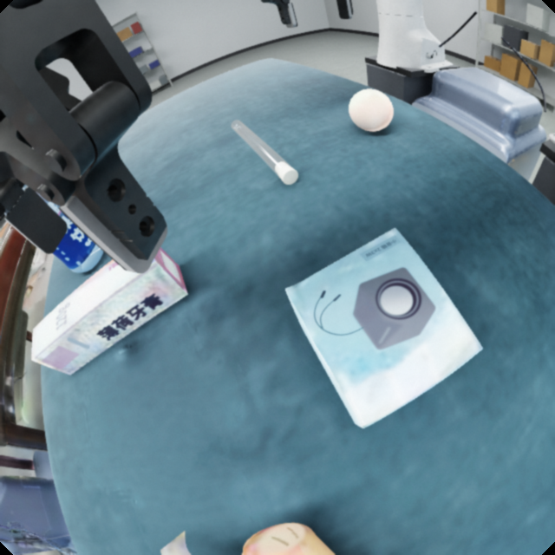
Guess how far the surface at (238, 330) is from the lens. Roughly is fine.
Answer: Roughly 22cm from the viewpoint.
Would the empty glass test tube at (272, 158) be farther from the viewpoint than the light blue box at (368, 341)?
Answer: Yep.
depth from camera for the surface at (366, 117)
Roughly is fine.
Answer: Its depth is about 29cm.
